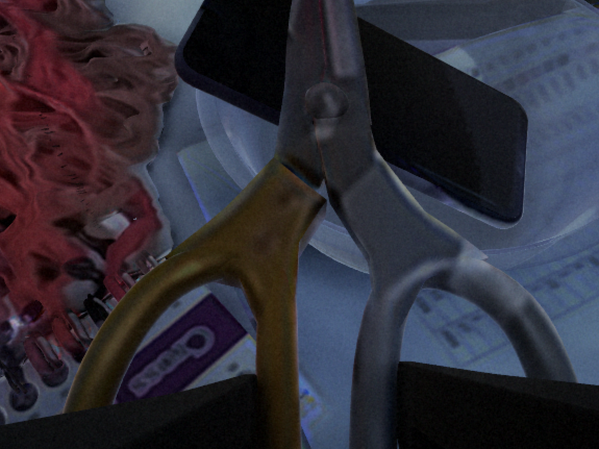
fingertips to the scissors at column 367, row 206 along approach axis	0.9 in
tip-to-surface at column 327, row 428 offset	0.1 in to the right, 2.4 in down, 3.6 in forward
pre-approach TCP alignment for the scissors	0.4 in to the right, 1.4 in up
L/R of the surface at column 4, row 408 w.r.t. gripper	left
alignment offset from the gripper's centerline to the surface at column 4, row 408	4.7 in to the left, 2.1 in down
